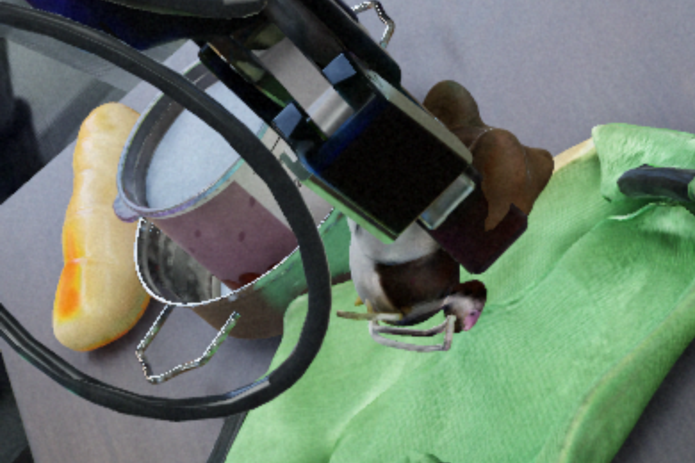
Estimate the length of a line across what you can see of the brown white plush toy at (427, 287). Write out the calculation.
True size: about 3.7 cm
Opposite edges: (352, 279), (486, 294)
Size in pixels = sqrt((486 - 352)^2 + (294 - 279)^2) = 135 px
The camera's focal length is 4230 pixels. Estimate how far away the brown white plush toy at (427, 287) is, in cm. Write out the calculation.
Distance = focal length * true size / size in pixels = 4230 * 3.7 / 135 = 115.9 cm
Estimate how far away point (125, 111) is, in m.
1.423
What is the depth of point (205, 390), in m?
1.325
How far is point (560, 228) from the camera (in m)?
1.250
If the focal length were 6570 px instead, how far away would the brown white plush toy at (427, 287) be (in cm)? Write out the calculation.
Distance = focal length * true size / size in pixels = 6570 * 3.7 / 135 = 180.1 cm
